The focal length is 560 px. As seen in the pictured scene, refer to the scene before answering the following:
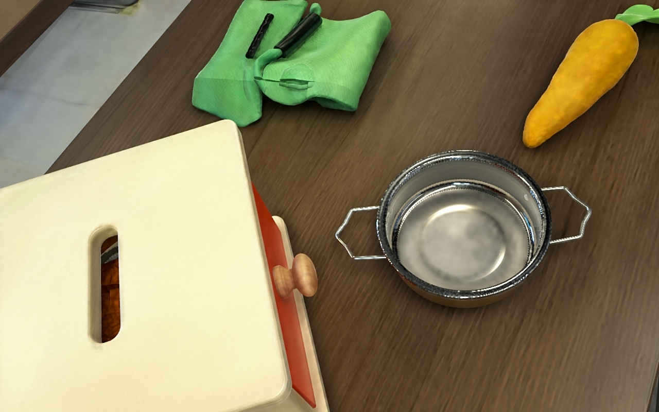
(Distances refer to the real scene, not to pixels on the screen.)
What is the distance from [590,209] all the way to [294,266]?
17.1 cm

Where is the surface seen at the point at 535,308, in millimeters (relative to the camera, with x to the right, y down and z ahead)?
(118, 59, 320)

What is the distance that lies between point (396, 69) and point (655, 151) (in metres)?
0.191

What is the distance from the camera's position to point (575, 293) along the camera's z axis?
320 mm

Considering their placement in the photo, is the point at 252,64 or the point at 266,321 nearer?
the point at 266,321

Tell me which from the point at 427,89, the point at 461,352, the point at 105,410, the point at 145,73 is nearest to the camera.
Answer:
the point at 105,410

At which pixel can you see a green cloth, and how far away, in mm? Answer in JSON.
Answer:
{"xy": [246, 72], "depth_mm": 430}

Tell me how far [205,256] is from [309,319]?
4.44 inches

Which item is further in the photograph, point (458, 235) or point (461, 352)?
point (458, 235)

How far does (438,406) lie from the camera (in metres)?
0.302

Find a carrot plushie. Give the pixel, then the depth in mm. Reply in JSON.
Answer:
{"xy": [576, 92], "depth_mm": 363}

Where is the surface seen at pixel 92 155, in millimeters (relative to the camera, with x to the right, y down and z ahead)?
(-194, -42, 454)

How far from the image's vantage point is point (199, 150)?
284 mm

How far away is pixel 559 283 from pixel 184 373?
0.219m

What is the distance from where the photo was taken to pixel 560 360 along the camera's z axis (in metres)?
0.302

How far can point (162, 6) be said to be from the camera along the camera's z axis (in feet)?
5.683

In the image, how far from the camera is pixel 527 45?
0.425m

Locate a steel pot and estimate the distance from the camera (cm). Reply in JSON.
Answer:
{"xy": [493, 224], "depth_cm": 35.1}

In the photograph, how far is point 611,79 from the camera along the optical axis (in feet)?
1.209

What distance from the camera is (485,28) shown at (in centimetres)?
44.3
